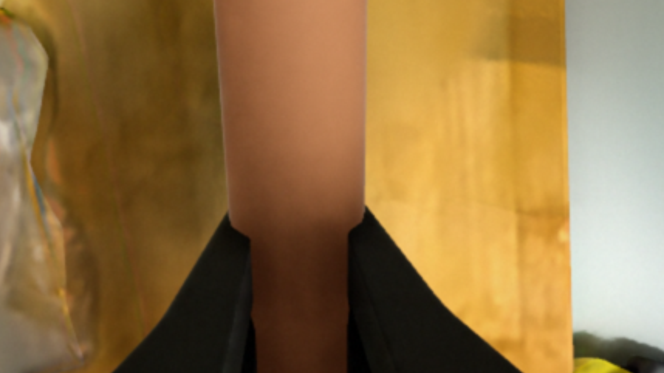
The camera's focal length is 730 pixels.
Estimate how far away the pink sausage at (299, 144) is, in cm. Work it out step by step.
True size ≈ 1.8 cm
Edges: (223, 144), (365, 144)
Size in pixels = 365 − 223 = 142 px
Distance from the camera = focal length × true size ÷ size in pixels = 730 × 1.8 ÷ 142 = 9.3 cm
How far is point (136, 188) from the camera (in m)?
0.253
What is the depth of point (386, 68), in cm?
24.8
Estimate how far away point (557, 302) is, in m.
0.260
